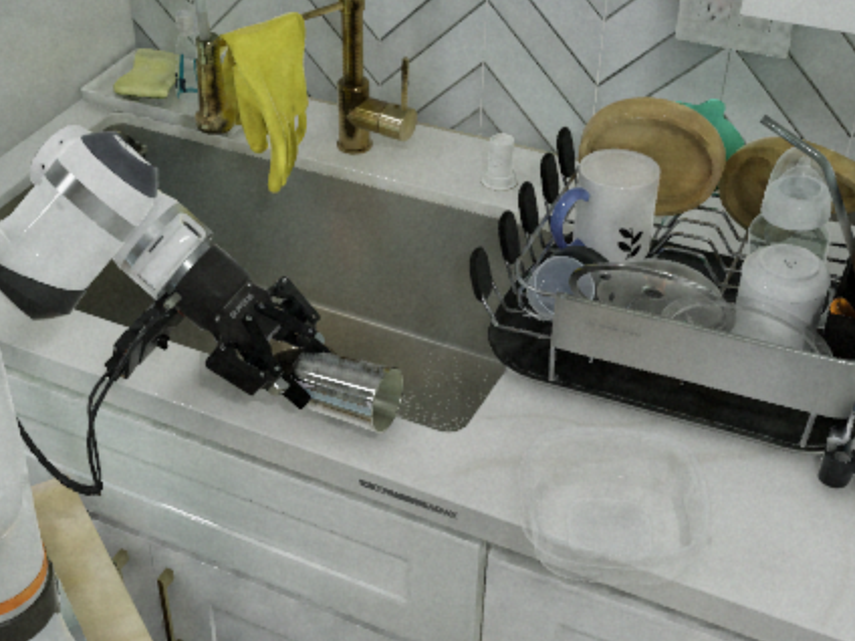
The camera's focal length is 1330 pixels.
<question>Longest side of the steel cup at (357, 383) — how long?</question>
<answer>about 0.4 ft</answer>
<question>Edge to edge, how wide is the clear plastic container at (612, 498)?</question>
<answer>about 0.5 ft</answer>
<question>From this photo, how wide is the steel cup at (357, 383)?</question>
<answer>about 0.2 ft</answer>
